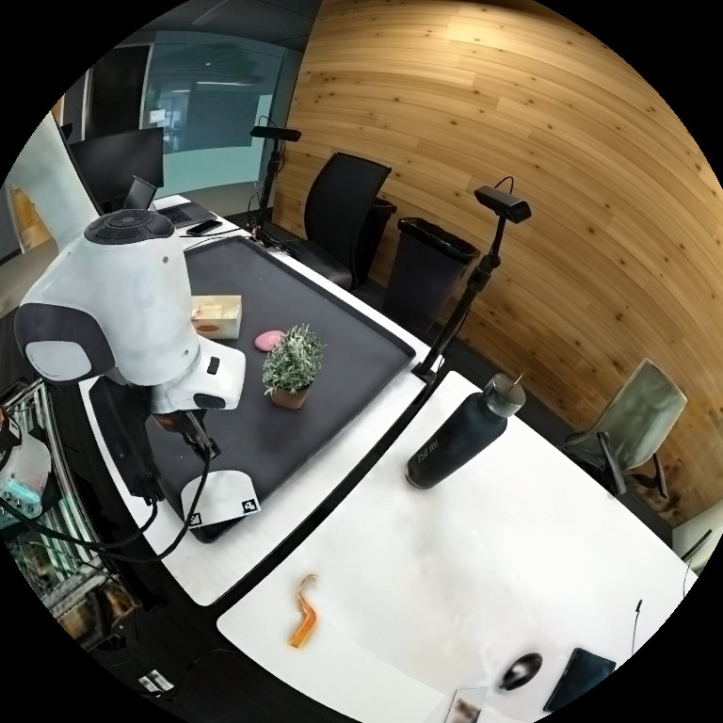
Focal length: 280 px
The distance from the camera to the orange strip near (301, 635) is 238 millimeters.
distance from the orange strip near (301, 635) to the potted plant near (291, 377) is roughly 398 millimeters
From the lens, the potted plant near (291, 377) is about 420 millimeters away.
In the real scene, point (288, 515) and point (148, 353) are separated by 319 millimeters, point to point.
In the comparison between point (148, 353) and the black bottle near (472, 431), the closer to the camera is point (148, 353).
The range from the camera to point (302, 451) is 449 millimeters.
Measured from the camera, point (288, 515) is 369 millimeters away.
